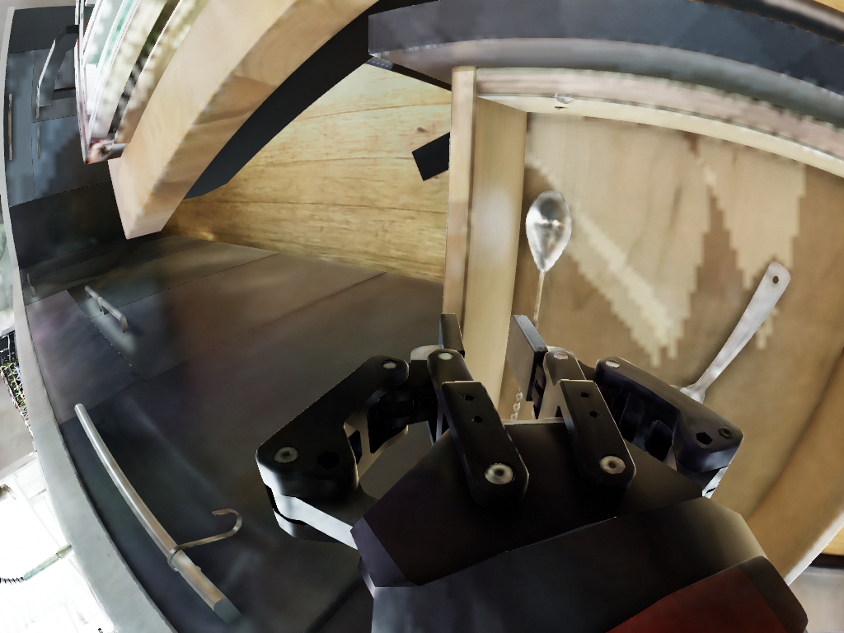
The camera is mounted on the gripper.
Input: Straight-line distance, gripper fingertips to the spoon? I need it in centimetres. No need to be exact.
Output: 10 cm.
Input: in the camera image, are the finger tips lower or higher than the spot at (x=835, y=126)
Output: Lower.
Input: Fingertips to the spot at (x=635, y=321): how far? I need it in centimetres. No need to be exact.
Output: 12 cm.
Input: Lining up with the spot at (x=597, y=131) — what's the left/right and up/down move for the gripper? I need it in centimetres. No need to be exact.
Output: 8 cm right / 10 cm up.
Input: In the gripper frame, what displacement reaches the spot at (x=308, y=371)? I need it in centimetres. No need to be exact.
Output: 18 cm left / 19 cm down / 27 cm forward.
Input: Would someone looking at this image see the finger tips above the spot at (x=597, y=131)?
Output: No.
